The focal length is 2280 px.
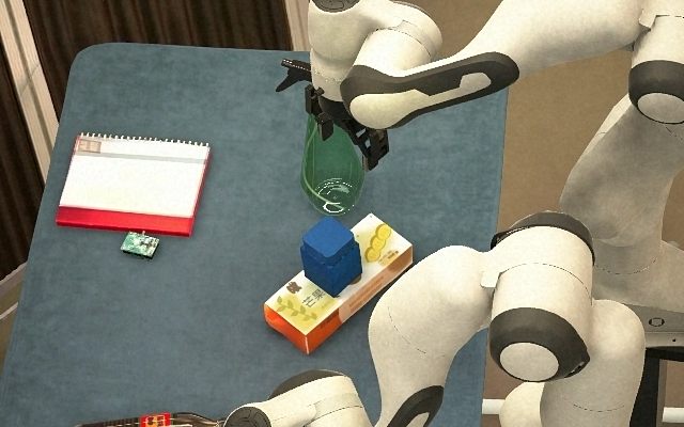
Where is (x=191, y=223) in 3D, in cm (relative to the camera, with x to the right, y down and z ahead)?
(-23.7, 1.6, 359.0)

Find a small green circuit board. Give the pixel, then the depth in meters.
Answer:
(150, 247), 3.562 meters

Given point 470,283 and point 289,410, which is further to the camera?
point 289,410

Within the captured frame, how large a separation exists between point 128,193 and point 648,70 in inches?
43.40

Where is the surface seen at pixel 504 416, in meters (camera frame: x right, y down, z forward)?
(0.207, 0.259, 2.901)

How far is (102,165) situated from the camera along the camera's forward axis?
3669 mm

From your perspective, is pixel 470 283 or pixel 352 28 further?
pixel 352 28

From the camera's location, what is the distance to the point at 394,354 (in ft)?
8.840

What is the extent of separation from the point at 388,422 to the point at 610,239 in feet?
2.036

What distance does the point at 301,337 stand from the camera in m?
3.407

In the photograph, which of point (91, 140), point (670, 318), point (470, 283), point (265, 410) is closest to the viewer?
point (470, 283)

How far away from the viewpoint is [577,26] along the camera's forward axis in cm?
282.7

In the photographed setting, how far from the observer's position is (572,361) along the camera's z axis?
2.578m

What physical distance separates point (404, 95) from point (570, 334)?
0.513 meters

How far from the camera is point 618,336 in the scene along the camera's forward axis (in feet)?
8.647

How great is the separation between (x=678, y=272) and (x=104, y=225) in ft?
2.982

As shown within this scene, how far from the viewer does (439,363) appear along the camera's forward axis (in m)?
2.704

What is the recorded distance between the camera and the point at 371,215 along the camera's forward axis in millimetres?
3523

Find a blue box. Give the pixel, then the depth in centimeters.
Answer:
[319, 252], 336.8 centimeters
